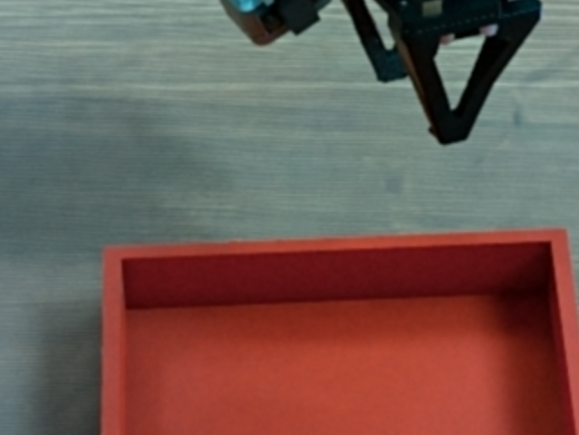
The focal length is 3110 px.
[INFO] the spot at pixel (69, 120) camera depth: 156 centimeters
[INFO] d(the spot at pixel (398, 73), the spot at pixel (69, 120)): 20 centimeters
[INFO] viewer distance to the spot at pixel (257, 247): 144 centimeters
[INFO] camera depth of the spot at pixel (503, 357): 143 centimeters
